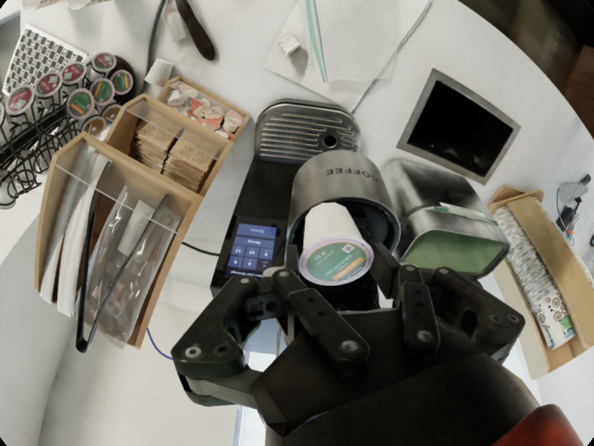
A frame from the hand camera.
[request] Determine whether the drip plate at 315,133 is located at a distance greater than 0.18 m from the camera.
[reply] Yes.
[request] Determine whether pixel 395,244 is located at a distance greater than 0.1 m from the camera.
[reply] Yes.
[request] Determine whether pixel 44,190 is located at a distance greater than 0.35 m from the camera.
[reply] No.
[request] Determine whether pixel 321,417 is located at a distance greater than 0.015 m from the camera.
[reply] Yes.
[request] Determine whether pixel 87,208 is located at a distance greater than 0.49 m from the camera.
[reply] No.
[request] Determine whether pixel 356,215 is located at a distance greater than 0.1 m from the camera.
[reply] Yes.
